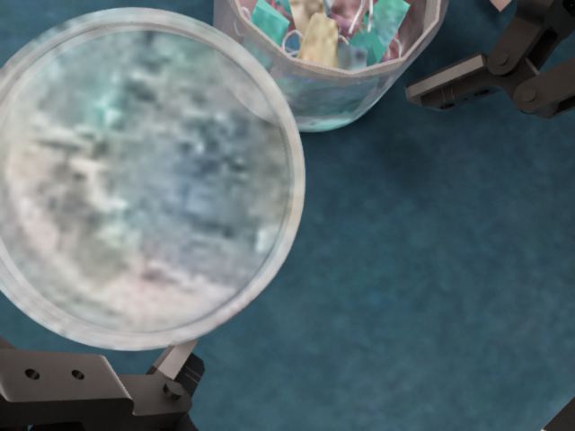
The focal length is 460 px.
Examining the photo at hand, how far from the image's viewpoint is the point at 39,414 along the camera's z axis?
73 millimetres

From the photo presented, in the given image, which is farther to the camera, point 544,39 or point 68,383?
point 544,39

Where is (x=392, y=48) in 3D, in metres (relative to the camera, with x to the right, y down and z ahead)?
(0.049, -0.079, 0.214)

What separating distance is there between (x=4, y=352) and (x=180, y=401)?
4.4 cm

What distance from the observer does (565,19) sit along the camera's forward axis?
0.18 meters

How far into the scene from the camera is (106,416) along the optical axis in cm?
8.5

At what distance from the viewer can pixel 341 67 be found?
0.20 m

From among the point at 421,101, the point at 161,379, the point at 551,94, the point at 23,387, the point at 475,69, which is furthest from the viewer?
the point at 421,101

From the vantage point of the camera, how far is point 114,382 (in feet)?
0.29

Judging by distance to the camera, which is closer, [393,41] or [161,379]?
[161,379]

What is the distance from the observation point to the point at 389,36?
199 millimetres

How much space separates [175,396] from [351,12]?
0.18 meters

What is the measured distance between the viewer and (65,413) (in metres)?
0.08

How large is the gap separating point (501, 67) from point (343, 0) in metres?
0.08

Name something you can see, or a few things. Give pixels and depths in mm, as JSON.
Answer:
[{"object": "teal rectangle", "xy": [388, 20], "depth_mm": 202}]

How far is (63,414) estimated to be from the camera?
0.252 feet

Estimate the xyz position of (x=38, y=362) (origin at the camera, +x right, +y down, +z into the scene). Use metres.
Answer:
(-0.043, 0.025, 0.079)

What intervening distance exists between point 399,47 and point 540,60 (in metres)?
0.06
